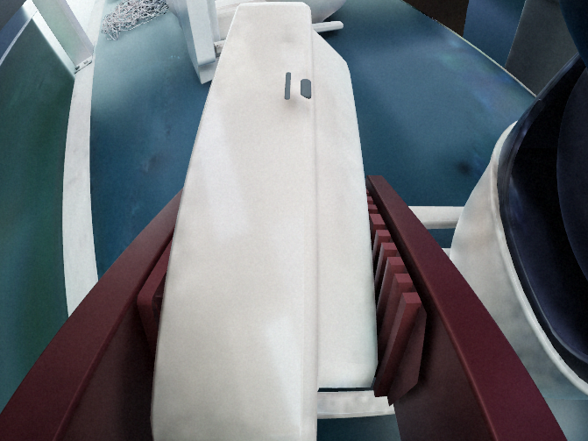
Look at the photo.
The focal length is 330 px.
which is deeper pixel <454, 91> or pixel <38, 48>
pixel <38, 48>
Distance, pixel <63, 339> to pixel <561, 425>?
around 24.3cm
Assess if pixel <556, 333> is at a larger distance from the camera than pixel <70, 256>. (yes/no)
no
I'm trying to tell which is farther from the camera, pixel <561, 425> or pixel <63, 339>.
pixel <561, 425>
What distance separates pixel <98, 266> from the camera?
around 24.2cm
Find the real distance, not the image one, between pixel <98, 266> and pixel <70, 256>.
around 4.1cm
